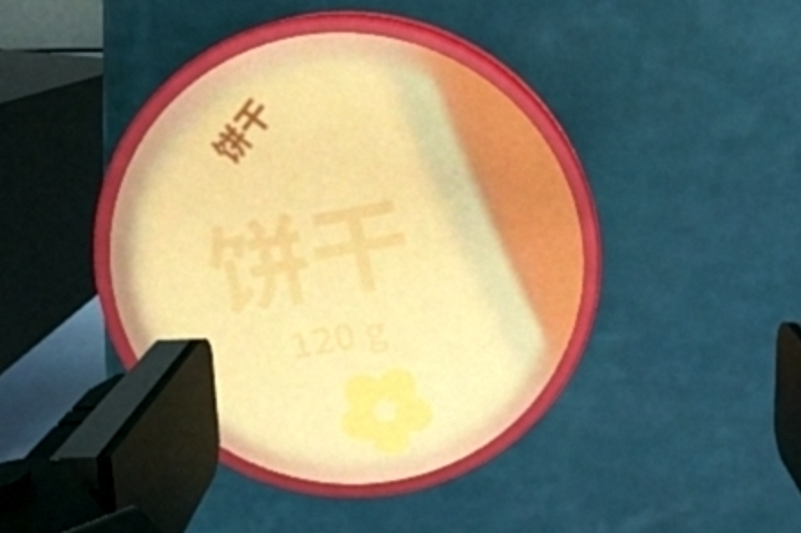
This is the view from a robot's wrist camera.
[request] what sideways move puts the gripper in line with the point at (217,320)? Use inches.
[reply] left: 2.6 inches
[request] How far sideways, vertically and forward or back is the point at (387,9) from the tool tip? Use inches.
[reply] left: 1.4 inches, then up: 1.9 inches, then forward: 7.3 inches
[request] Forward gap along the tool axis between gripper tips and the point at (217,320)? Use inches.
[reply] ~2.9 inches
